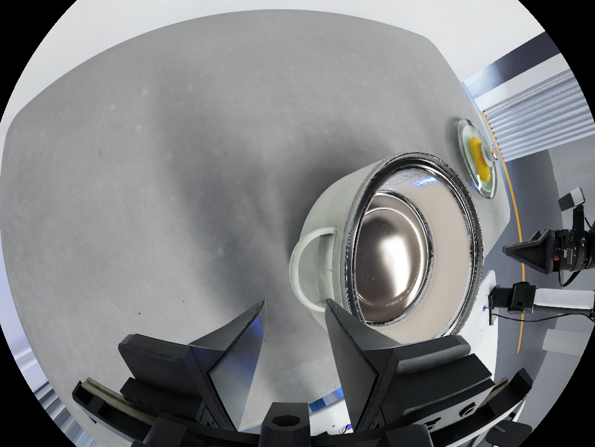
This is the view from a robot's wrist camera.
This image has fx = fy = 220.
Of pixel (x=279, y=123) and pixel (x=150, y=276), the manipulator's fingertips sit nearer to pixel (x=150, y=276).
Pixel (x=164, y=227) lies to the gripper's left.
The approach-axis offset between the TCP and pixel (x=164, y=227) is 5 inches.
